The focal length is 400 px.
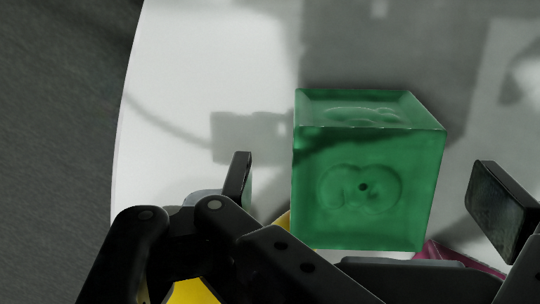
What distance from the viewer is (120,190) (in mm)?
219

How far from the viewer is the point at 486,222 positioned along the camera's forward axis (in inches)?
5.58

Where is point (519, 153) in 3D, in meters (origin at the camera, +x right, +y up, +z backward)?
(0.125, -0.001, -0.198)

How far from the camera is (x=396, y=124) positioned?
15.5 centimetres

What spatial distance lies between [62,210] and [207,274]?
117.9cm

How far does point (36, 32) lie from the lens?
0.921 meters

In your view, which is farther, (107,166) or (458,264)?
(107,166)

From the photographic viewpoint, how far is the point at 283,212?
0.220 m

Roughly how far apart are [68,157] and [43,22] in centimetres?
35.0

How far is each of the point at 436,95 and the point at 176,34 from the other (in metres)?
0.125

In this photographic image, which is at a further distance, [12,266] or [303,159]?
[12,266]

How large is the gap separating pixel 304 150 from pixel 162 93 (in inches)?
3.40

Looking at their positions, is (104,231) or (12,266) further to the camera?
(12,266)

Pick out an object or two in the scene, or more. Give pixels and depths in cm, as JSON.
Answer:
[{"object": "green building block", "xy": [343, 170], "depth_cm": 15.0}]

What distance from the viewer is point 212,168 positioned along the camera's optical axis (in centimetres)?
21.0

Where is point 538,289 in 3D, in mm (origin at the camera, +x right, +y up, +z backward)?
(54, -28, -80)

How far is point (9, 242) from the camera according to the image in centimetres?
119.7

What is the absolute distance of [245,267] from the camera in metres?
0.095
